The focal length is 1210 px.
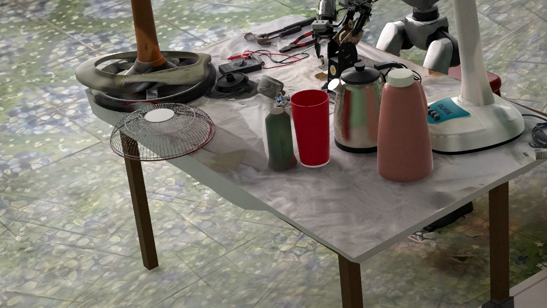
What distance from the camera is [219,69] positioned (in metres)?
4.080

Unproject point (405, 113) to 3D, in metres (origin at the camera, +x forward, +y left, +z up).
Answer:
(3.237, -0.354, 0.109)

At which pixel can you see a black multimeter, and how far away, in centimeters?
(249, 67), 405.3 centimeters

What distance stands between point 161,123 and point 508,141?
3.362 ft

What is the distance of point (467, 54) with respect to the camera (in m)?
3.437

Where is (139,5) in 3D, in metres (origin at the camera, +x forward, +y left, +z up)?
(3.894, 0.432, 0.477)

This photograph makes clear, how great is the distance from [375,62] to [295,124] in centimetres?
72.2

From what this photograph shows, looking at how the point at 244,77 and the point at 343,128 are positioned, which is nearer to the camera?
the point at 343,128

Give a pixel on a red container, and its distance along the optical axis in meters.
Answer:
[316,135], 3.389 meters

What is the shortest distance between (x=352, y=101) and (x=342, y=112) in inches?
1.91

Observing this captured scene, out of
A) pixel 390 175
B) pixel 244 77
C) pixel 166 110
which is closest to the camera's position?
pixel 390 175

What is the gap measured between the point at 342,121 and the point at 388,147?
8.77 inches

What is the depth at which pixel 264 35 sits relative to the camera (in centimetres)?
427.1

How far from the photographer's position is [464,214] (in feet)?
14.405

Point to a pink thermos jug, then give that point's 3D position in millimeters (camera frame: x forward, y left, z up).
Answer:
[405,137], at (3260, -355, 45)

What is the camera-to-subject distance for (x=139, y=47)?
3.970 meters

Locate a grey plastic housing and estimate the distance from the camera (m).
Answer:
[103, 79], 3.962 m

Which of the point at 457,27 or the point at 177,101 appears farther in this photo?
the point at 177,101

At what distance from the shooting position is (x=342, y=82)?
3.445m

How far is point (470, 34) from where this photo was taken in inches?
134.02

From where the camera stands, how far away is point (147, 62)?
3.980m
